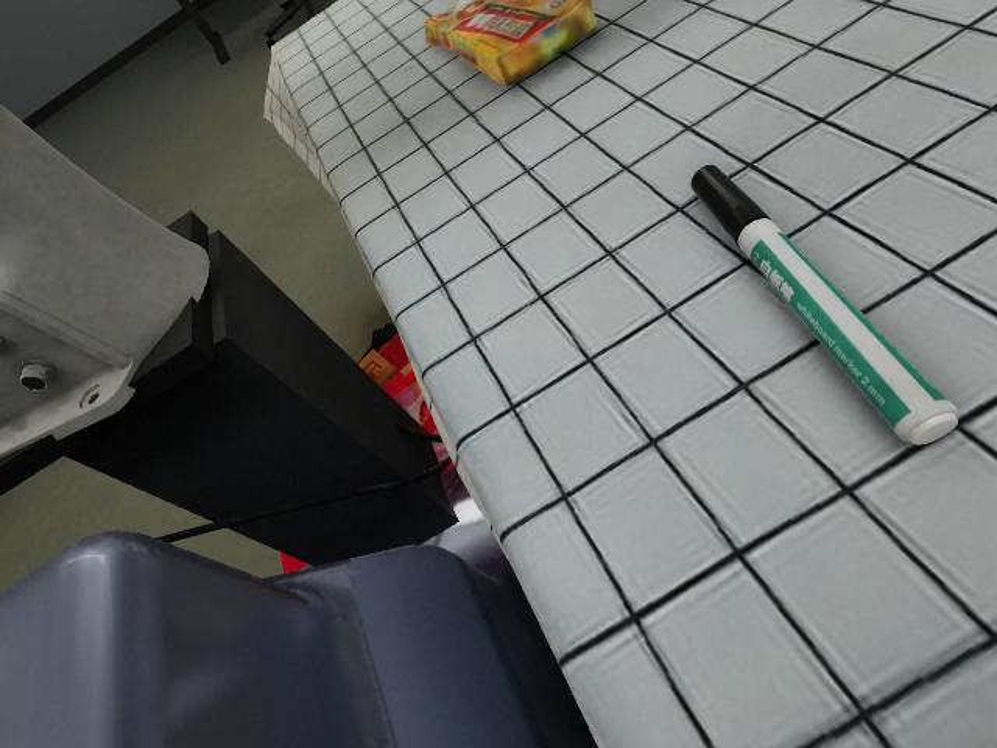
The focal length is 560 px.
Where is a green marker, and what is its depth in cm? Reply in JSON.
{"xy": [873, 351], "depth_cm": 17.5}
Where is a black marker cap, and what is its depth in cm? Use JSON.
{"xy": [745, 209], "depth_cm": 22.6}
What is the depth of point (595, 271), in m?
0.26
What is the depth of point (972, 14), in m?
0.26
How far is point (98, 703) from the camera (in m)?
0.21
